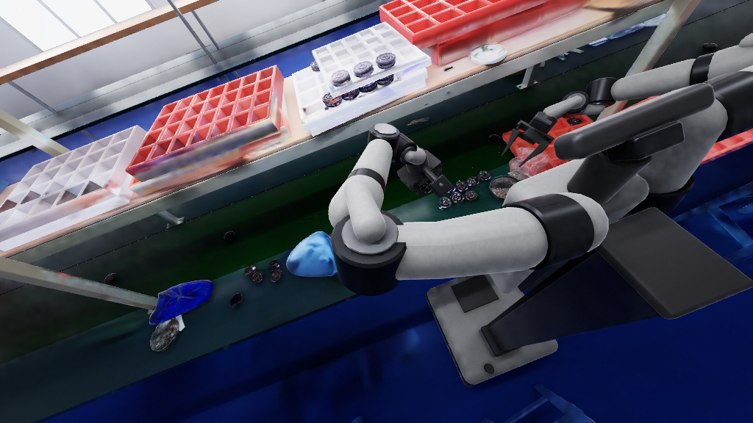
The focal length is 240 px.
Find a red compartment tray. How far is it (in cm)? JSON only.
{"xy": [176, 136], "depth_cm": 62.7}
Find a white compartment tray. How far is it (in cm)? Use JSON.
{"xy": [70, 194], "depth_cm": 64.4}
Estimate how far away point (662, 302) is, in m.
0.291
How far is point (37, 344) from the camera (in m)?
1.024
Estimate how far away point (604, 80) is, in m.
0.586
